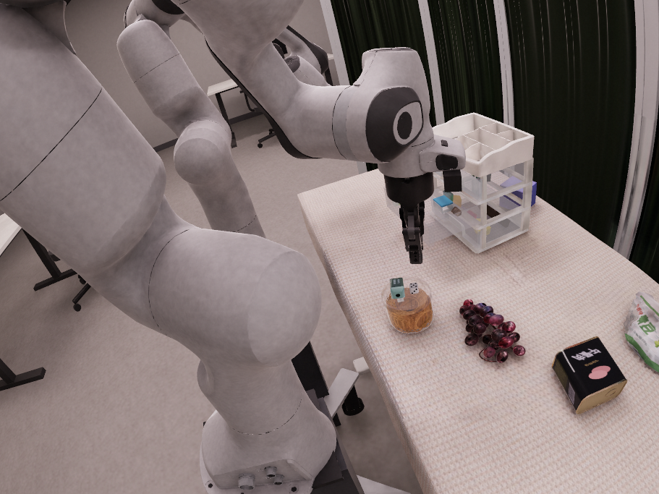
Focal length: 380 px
Straight-line distance, the black meat can at pixel (588, 389) to the spot at pixel (223, 288): 0.508 m.
The estimated depth of the black meat can at pixel (588, 389) from the camera is 0.434 m.
Between the spot at pixel (466, 281) and the spot at pixel (235, 414), the distance is 0.540 m.
